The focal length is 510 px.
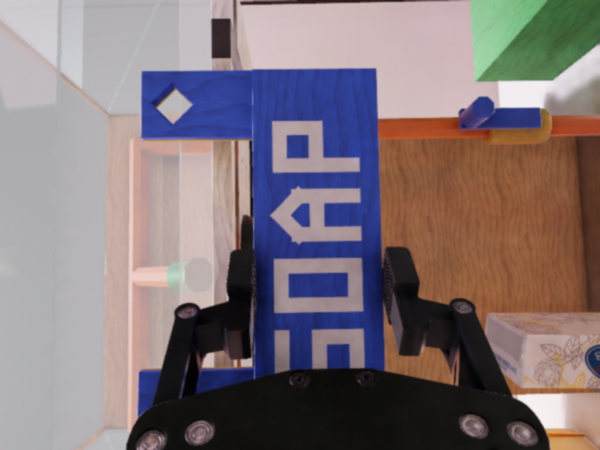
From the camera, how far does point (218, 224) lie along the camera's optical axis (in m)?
0.20

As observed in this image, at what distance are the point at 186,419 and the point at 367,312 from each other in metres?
0.08

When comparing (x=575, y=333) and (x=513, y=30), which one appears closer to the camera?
(x=575, y=333)

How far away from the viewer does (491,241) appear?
0.42 meters

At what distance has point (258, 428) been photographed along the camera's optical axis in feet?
0.36

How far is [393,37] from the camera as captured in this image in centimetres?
61.9

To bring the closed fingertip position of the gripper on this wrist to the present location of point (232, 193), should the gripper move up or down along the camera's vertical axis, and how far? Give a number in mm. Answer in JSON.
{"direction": "up", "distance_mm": 30}

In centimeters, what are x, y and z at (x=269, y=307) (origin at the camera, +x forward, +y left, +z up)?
(17.2, 1.0, -2.8)

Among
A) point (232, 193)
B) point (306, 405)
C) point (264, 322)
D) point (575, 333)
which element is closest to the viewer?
point (306, 405)

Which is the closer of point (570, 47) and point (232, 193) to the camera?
point (232, 193)

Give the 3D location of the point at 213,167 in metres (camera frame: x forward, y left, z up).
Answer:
(0.206, 0.035, 0.023)

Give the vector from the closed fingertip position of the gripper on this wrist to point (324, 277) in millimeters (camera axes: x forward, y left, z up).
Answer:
(2, -2, -1)

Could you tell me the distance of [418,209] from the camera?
420 millimetres

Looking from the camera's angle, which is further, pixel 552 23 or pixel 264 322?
pixel 552 23

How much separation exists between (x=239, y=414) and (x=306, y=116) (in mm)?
104

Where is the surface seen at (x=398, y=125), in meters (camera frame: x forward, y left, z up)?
(0.367, -0.071, 0.072)

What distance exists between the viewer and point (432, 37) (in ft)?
2.03

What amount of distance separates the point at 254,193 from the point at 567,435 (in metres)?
0.41

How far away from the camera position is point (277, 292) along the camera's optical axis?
173 mm

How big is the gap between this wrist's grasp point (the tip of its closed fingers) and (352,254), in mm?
13

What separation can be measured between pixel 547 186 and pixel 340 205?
31.5cm

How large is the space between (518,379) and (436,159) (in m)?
0.18

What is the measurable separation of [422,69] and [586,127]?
0.915 feet

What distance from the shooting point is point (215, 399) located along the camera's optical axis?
11.7cm

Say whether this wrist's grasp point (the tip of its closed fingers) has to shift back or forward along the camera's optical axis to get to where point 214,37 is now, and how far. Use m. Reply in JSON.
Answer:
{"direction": "forward", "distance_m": 0.040}

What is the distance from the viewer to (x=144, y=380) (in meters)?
0.17

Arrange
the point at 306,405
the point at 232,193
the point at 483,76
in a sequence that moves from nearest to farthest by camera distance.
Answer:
the point at 306,405, the point at 232,193, the point at 483,76
